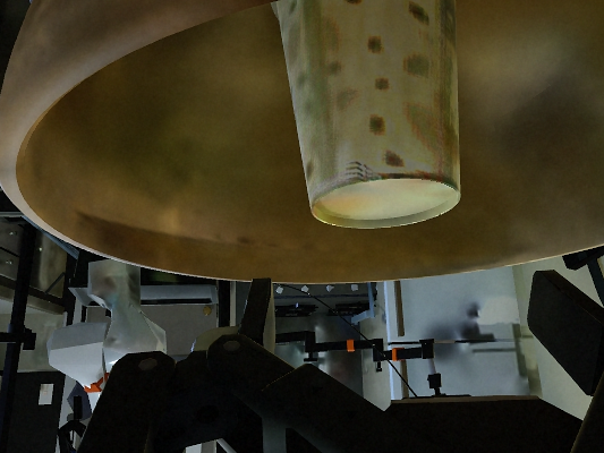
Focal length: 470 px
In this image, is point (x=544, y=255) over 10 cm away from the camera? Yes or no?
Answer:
Yes.
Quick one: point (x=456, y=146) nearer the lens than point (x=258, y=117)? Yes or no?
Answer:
Yes.
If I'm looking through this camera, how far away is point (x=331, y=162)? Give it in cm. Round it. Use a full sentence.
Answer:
Measured from the camera, point (x=331, y=162) is 17 cm away.
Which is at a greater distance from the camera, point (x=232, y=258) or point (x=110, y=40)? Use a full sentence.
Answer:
Seen from the camera, of point (x=232, y=258) and point (x=110, y=40) the further one is point (x=232, y=258).
